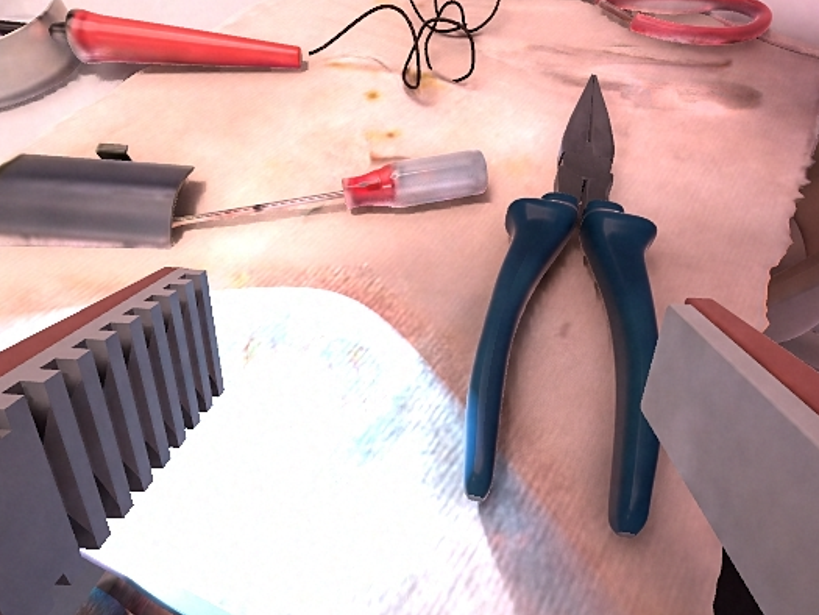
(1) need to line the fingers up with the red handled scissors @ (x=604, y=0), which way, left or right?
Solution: Going by the photo, right.
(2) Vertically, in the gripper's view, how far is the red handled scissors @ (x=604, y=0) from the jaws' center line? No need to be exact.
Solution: Looks like 9 centimeters up.
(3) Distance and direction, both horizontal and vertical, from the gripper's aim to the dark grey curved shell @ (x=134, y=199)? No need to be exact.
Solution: It needs 11 centimeters to the left and 0 centimeters up.
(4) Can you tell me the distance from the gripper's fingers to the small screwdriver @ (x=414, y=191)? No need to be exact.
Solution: 12 centimeters, roughly.
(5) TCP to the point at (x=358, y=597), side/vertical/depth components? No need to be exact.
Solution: It's 2 centimeters to the left, 8 centimeters down and 2 centimeters forward.
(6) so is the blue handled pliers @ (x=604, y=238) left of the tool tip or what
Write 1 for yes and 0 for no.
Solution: 0
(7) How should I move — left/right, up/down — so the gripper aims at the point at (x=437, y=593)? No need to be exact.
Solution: Just 0 centimeters to the right and 8 centimeters down.
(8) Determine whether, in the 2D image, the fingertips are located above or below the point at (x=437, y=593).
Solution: In the 2D image, the fingertips are above the point at (x=437, y=593).
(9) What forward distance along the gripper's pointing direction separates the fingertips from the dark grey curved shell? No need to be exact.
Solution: 11 centimeters or so.
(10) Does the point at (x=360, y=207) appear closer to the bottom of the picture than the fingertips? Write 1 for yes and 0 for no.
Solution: 0.
